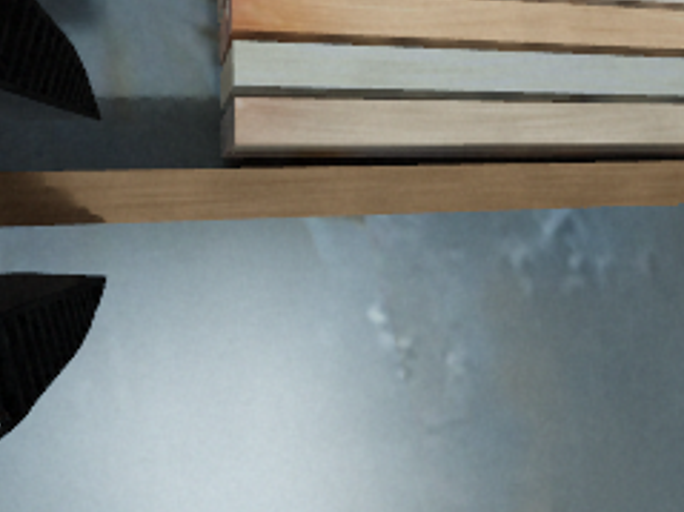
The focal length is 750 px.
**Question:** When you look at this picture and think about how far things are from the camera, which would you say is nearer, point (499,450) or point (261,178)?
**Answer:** point (261,178)

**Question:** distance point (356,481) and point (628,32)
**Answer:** 19.0 centimetres

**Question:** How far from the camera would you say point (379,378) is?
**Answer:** 29.0 centimetres

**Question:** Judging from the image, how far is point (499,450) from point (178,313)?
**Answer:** 13.9 centimetres

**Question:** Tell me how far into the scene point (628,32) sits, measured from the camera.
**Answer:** 23.3 centimetres

